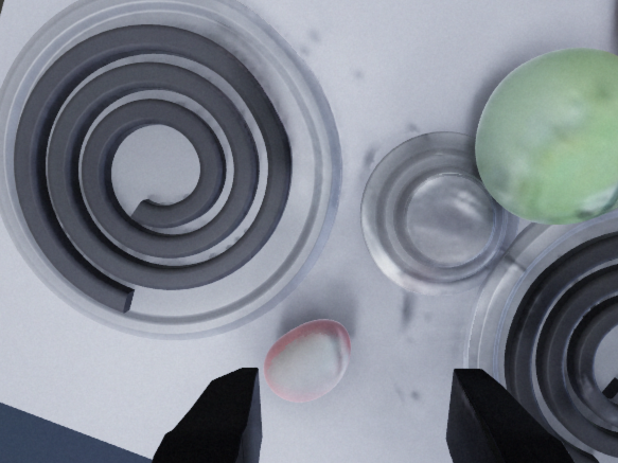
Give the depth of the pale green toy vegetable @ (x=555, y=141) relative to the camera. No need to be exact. 6 in
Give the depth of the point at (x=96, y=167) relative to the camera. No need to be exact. 7 in
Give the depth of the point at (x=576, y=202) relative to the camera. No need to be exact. 6 in
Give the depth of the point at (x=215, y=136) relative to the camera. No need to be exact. 8 in
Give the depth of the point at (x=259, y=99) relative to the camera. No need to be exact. 7 in
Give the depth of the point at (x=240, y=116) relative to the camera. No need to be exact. 7 in
